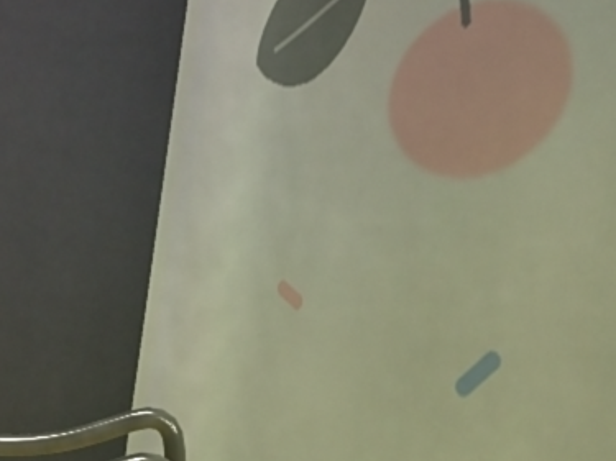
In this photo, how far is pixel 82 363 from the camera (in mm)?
285

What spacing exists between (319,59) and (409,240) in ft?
0.221

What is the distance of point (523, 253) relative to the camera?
0.237 meters

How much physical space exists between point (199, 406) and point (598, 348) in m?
0.130

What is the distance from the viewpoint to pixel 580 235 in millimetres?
227

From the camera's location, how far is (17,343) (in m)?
0.271

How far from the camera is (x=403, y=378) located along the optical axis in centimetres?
25.8

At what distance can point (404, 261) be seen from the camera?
0.864 ft

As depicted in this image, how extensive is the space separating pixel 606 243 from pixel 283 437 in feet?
0.366

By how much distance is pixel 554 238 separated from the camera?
0.232 meters

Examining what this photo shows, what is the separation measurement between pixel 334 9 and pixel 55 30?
8.2 cm

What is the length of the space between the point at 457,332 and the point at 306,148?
7.9cm

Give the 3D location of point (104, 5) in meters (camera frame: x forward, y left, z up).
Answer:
(0.281, 0.058, 0.064)

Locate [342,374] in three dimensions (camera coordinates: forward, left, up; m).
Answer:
(0.274, -0.009, -0.040)

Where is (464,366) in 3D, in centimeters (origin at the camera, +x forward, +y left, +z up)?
(24.4, -3.7, -3.3)

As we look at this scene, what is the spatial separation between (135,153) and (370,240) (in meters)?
0.075

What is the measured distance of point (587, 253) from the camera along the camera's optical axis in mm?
225

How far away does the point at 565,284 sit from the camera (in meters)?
0.228
